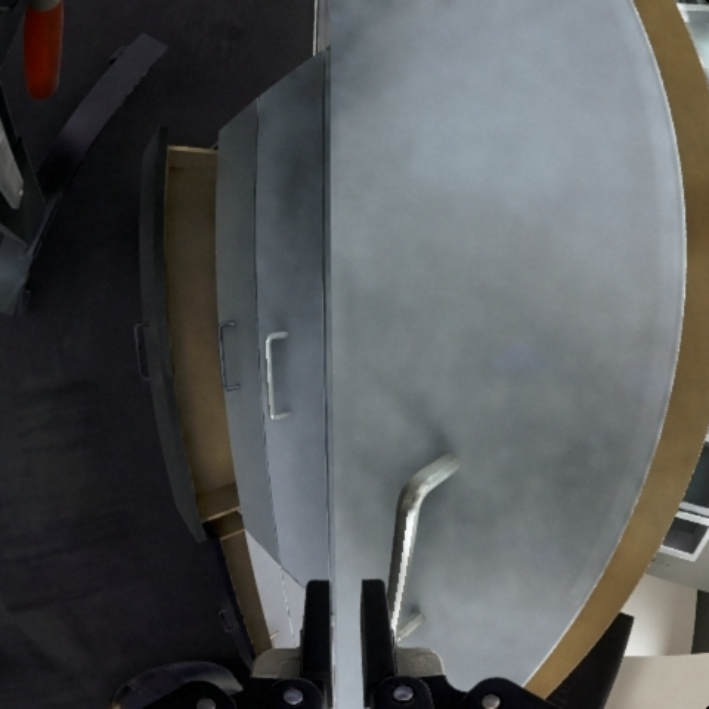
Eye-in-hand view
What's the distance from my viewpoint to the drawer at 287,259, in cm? 38.4cm
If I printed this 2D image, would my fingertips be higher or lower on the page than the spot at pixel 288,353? Lower
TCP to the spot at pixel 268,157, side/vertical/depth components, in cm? 9.2cm to the left, then 28.3cm up, then 33.4cm forward
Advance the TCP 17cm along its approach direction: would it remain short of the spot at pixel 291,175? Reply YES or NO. YES
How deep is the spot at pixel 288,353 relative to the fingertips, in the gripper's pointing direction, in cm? 32.4cm
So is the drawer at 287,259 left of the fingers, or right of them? Left
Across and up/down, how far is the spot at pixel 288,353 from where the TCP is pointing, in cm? 6.2cm to the left, then 3.6cm up
